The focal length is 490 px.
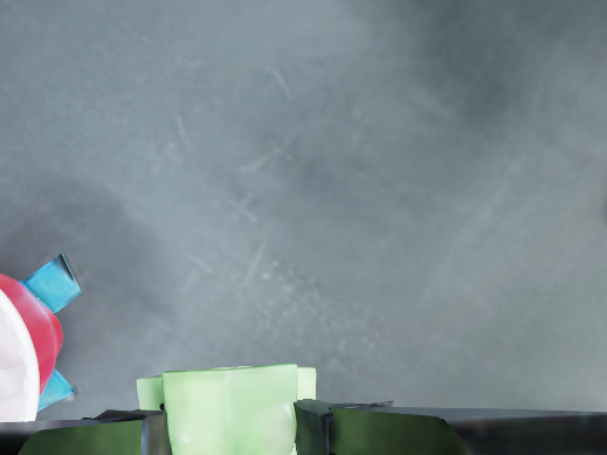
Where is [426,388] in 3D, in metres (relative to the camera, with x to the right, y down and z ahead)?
(0.072, 0.100, 0.299)

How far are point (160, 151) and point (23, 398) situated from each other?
150mm

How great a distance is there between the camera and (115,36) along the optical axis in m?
0.275

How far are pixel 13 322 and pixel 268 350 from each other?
15.5 centimetres

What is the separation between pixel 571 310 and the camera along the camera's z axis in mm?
324

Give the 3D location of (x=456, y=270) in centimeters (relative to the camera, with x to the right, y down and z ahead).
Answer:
(8.8, 2.9, 30.9)

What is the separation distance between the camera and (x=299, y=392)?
0.126 metres

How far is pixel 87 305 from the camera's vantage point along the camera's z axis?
0.847 feet

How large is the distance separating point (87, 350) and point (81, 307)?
0.082ft

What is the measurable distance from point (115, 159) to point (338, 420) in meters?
0.225

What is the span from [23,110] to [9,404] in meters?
0.158

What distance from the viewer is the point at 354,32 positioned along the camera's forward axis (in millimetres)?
307

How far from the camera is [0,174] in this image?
25.4 cm

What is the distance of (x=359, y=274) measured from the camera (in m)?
0.296

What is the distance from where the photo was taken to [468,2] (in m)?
0.324

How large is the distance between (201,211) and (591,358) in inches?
10.08

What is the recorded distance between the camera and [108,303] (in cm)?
26.1

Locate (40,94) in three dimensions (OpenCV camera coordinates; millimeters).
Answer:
(-146, -72, 263)
